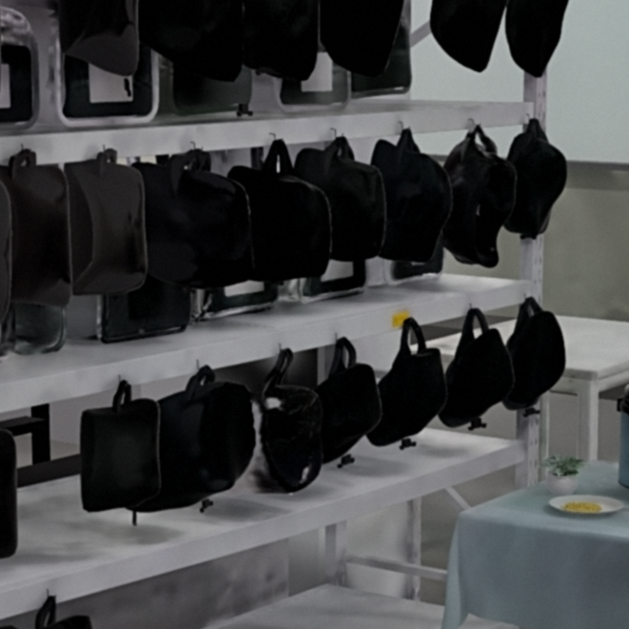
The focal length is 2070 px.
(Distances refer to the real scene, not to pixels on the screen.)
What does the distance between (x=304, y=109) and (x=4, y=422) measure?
3.589 ft

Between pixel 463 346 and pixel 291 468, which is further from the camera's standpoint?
pixel 463 346

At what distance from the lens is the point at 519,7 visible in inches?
188.63

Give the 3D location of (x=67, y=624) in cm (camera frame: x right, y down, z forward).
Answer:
(-44.0, 55.2, 366.4)

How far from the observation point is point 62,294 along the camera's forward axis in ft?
11.749

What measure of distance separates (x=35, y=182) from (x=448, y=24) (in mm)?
1375

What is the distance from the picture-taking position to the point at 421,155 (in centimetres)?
443.5

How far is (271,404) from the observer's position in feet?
13.578

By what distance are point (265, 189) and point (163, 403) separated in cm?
47.1

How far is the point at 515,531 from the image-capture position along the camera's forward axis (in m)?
4.180

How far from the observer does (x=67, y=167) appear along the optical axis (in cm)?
367.1

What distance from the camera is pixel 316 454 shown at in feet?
13.799

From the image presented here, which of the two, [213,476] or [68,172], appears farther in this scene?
[213,476]

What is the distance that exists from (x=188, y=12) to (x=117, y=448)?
2.644 feet

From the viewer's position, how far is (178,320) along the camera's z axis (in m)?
4.139

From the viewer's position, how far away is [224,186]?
12.829 ft

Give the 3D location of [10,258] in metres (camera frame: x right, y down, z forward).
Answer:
(-0.504, -0.093, 3.434)

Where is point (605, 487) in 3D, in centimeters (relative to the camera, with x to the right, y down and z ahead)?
(62.9, 37.4, 448.2)

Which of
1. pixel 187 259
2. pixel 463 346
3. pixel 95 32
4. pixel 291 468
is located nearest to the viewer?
pixel 95 32

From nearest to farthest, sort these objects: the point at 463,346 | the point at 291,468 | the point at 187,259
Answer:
the point at 187,259 → the point at 291,468 → the point at 463,346

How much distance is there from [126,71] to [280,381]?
0.810 metres

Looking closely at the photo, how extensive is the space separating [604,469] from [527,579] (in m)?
0.563

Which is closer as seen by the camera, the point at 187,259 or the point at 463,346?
the point at 187,259
